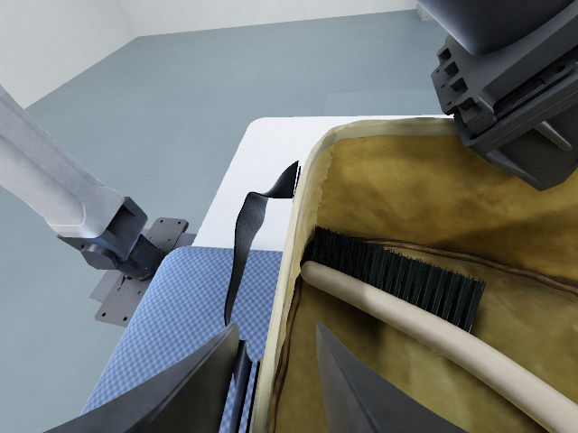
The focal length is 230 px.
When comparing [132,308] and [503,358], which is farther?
[132,308]

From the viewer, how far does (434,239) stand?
0.241 m

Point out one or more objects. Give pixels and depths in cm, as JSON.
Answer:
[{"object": "beige brush", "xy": [456, 303], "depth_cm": 17.2}]

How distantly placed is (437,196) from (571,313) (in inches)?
5.99

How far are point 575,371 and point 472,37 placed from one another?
0.822 feet

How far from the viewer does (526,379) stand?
0.139 m

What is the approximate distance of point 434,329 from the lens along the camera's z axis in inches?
6.42

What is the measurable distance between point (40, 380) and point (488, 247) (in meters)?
1.511

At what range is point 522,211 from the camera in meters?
0.189

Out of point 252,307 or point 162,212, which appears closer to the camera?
point 252,307

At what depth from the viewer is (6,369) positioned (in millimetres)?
971

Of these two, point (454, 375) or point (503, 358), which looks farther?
point (454, 375)

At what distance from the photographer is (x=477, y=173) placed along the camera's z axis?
176 millimetres

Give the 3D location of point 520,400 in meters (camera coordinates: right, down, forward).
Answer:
(0.137, 0.109, 0.139)

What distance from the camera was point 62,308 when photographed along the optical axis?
1.106 meters

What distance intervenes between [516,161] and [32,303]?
1.770 meters

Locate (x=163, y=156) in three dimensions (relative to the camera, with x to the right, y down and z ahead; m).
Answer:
(-0.940, -0.452, 1.759)

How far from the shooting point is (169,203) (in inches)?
57.02
